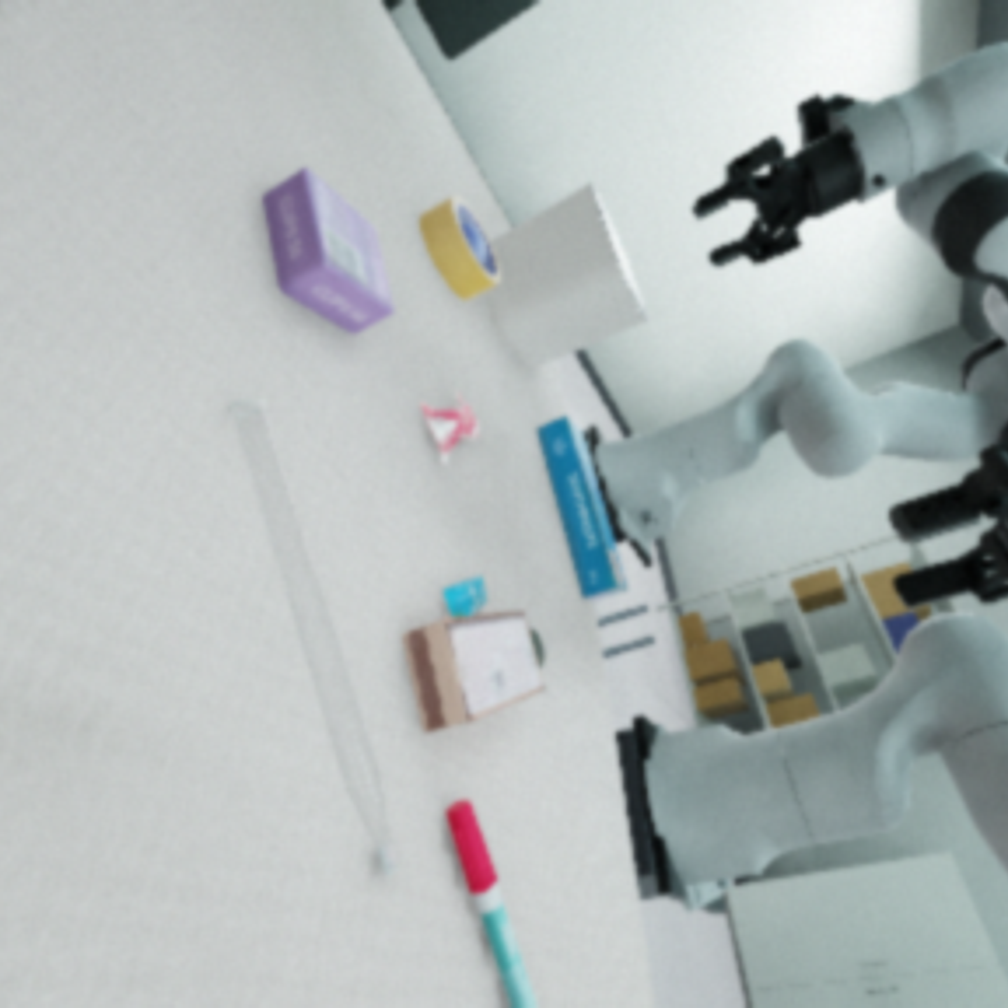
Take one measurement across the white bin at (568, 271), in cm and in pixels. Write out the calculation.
Real span ≈ 16.8 cm
Edges: (490, 315), (622, 249)
Apparent span = √((622 - 490)² + (315 - 249)²) = 148 px
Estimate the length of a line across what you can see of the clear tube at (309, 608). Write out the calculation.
Real span ≈ 22.3 cm
Edges: (244, 399), (392, 874)
Apparent span = √((392 - 244)² + (874 - 399)²) = 498 px
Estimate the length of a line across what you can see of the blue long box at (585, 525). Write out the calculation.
Real span ≈ 21.7 cm
Edges: (555, 420), (606, 598)
Apparent span = √((606 - 555)² + (598 - 420)²) = 185 px
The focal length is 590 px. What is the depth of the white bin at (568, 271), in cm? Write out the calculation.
Depth = focal length · real span / apparent span = 590 · 16.8 / 148 = 67.0 cm
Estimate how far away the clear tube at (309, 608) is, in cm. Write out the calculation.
Depth = focal length · real span / apparent span = 590 · 22.3 / 498 = 26.4 cm
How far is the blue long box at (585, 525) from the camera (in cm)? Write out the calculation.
Depth = focal length · real span / apparent span = 590 · 21.7 / 185 = 69.2 cm
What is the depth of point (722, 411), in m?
0.895
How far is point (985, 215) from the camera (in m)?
0.588
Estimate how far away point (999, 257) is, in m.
0.609
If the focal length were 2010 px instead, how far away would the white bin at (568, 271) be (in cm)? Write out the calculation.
Depth = focal length · real span / apparent span = 2010 · 16.8 / 148 = 228.2 cm
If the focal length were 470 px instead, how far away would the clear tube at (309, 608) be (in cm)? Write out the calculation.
Depth = focal length · real span / apparent span = 470 · 22.3 / 498 = 21.0 cm
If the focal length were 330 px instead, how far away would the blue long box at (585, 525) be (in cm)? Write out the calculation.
Depth = focal length · real span / apparent span = 330 · 21.7 / 185 = 38.7 cm
